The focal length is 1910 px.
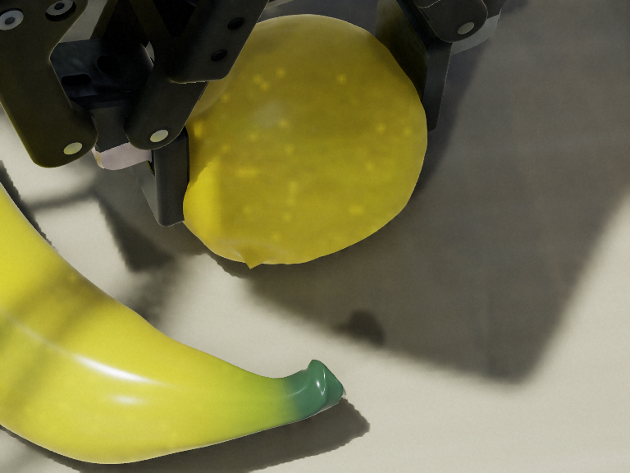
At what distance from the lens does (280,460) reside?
42.3cm

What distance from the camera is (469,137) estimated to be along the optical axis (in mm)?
466

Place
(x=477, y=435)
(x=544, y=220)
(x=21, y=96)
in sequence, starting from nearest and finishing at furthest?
(x=21, y=96), (x=477, y=435), (x=544, y=220)

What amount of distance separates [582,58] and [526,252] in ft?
0.191

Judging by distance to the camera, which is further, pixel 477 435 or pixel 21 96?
pixel 477 435

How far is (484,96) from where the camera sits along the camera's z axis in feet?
1.549

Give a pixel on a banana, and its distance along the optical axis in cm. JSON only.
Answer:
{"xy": [87, 376], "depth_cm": 39.3}

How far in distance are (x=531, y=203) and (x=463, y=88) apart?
0.036 meters

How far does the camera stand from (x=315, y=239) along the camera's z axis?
0.420 m

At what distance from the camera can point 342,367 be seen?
435 mm

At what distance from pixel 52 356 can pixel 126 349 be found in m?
0.015

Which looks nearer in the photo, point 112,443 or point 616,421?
point 112,443

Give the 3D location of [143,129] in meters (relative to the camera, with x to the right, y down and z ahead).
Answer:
(-0.035, -0.022, 0.386)

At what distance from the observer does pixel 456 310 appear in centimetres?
44.3

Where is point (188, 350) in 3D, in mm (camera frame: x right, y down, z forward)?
(-27, 24, 400)

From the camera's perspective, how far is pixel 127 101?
0.386m

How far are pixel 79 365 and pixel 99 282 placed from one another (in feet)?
0.176

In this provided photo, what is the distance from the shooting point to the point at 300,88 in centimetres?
40.7
